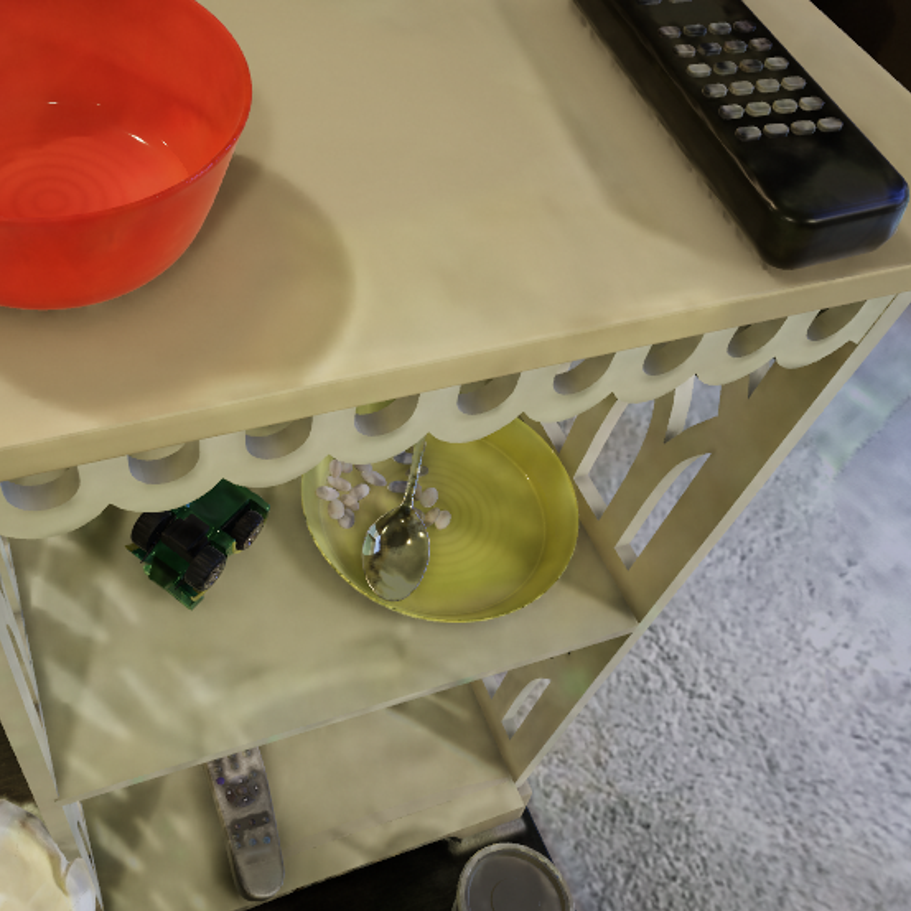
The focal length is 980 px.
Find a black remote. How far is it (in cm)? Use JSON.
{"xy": [732, 89], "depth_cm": 33.2}
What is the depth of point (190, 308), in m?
0.285
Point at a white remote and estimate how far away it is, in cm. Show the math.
Position in the image: (252, 808)
Endpoints: (222, 834), (275, 819)
Size in pixels = √((275 - 222)² + (834 - 819)²) = 55 px
Real size ≈ 4.5 cm
Distance = focal length · real size / size in pixels = 980 · 4.5 / 55 = 80.2 cm
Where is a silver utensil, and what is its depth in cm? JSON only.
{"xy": [407, 557], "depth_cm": 63.2}
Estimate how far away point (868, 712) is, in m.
1.489
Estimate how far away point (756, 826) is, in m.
1.366
